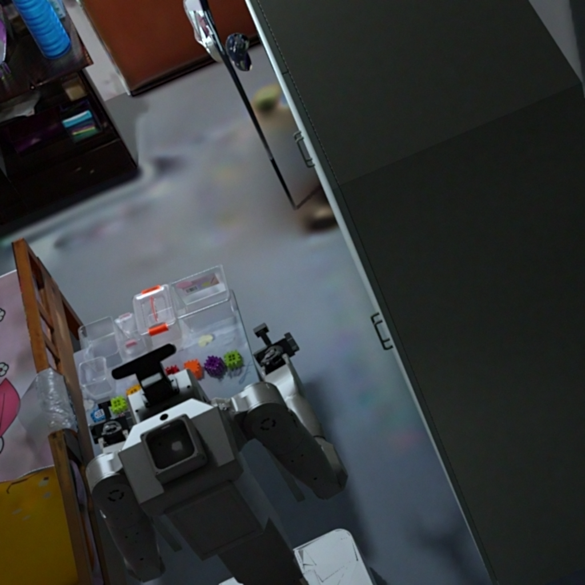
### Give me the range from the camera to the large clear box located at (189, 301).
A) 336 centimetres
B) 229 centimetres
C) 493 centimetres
C) 493 centimetres

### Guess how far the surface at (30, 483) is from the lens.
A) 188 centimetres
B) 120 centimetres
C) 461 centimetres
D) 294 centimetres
C) 461 centimetres

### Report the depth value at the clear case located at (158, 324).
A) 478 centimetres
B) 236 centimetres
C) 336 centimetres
A) 478 centimetres

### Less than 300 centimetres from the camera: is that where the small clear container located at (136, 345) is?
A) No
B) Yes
A) No

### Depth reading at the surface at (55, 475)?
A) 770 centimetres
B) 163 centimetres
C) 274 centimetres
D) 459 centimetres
D) 459 centimetres

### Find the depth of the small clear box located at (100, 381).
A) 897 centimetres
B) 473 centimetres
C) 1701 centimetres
B) 473 centimetres

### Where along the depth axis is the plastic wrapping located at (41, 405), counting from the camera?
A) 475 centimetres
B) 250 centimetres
A) 475 centimetres

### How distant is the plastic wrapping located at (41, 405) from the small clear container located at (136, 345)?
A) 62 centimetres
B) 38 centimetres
B) 38 centimetres

